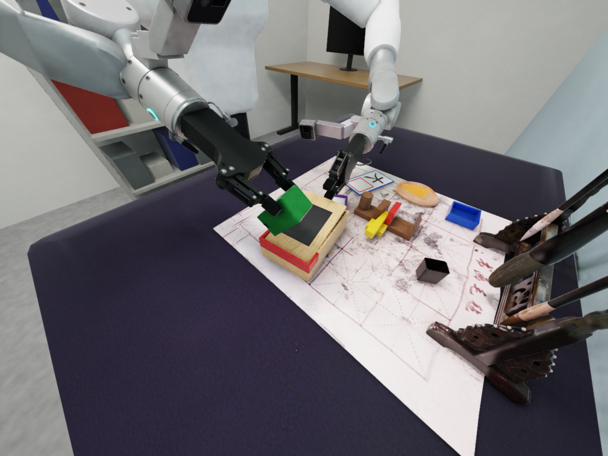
Prompt: Give the 3D distance separating the green block at column 296, row 202 and the brown wooden toy at column 363, row 204.
Response: 0.25m

Prompt: what is distance of the large thick brush at column 533, row 261 to the camera
Response: 0.23m

Prompt: dist the surface at column 531, row 152 to the case at column 281, row 254?
Response: 1.63m

Prompt: I'd like the distance from the camera to the case at column 281, row 254.
Response: 0.32m

Prompt: At what distance from the camera does the thin black brush at column 591, row 287 appear?
Response: 0.16m

Prompt: I'm trying to figure out if the brown wooden toy at column 363, row 204 or the dark wooden brush rack at column 517, row 345 is closer to the camera. Which?
Response: the dark wooden brush rack

Prompt: Is the camera closer to the surface at column 104, row 27 than to the surface at column 242, row 274?
Response: yes

Prompt: Please verify whether the lens is less than 0.39m from the surface at column 427, row 344.
Response: yes

